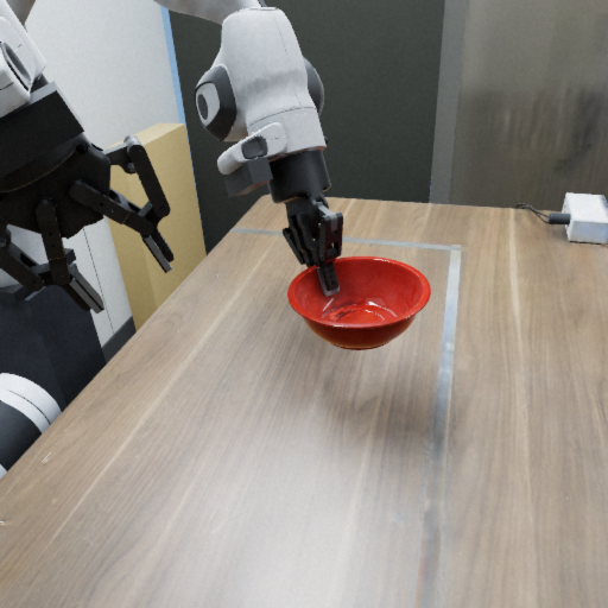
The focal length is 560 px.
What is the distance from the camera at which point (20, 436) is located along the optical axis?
92.6cm

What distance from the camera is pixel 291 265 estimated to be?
1026 millimetres

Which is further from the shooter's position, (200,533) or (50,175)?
(200,533)

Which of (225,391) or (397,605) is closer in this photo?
(397,605)

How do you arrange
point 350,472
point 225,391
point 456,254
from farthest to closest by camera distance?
point 456,254, point 225,391, point 350,472

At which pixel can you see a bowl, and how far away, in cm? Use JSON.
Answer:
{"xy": [363, 314], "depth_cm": 69.0}

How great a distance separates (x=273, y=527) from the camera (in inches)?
21.92

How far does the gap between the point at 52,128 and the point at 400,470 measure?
0.48m

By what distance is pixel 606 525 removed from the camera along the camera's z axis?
54.1cm

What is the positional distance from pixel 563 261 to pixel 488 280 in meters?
0.16

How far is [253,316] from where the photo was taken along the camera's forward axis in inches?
34.89

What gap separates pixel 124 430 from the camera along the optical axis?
0.68 metres

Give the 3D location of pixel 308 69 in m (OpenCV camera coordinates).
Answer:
(0.006, -0.319, 0.758)

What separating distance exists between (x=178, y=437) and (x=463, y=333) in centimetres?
43.0

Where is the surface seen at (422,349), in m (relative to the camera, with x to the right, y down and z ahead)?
(0.167, 0.065, 0.791)

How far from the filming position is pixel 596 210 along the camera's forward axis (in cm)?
105.1

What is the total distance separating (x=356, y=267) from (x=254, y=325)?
22.3cm

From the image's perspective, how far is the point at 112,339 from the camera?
221.4 centimetres
